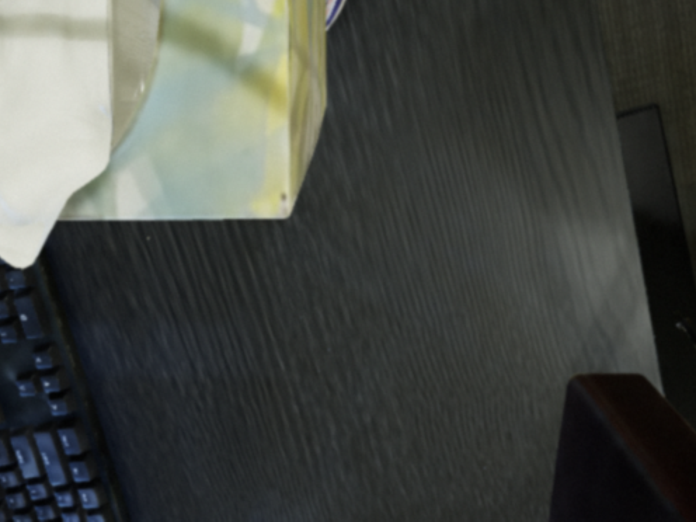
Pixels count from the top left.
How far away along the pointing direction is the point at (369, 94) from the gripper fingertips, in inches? 16.2 in.
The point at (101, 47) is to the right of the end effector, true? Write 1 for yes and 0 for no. 0
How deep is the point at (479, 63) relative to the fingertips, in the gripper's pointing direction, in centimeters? 40.0 cm.
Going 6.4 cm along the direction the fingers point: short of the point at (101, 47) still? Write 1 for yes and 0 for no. 1
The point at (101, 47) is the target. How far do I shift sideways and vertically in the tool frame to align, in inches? 1.3 in left / 1.4 in up.
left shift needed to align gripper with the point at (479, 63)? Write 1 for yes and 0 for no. 0
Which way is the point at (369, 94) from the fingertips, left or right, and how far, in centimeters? 6.6 cm right.
